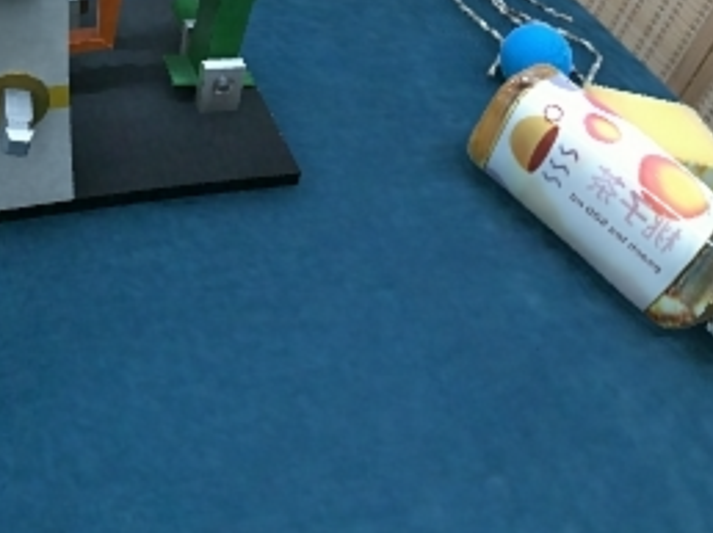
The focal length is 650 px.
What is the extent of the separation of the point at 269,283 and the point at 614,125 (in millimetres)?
188

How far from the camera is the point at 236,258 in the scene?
0.866 feet

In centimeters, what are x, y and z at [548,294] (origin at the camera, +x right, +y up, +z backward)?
(9.2, -1.3, -30.3)

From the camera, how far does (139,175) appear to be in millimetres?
265

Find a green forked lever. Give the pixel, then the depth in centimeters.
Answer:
(219, 15), 27.4 centimeters

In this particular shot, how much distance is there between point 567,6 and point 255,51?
1.184ft

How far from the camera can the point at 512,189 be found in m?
0.331

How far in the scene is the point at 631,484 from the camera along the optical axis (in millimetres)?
245

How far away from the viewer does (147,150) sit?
0.906 feet

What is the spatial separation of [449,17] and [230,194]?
0.912ft

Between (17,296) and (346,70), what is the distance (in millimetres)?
239

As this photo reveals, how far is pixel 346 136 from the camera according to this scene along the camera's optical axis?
33.7cm

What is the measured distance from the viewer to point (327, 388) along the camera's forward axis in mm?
236

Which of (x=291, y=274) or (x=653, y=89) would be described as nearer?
(x=291, y=274)

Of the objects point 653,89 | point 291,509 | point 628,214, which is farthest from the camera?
point 653,89

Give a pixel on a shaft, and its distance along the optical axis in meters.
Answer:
(15, 109), 0.191 meters

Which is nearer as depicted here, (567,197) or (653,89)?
(567,197)

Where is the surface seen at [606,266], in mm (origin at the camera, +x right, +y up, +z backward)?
(125, 1, -309)

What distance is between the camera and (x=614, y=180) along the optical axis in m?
0.288
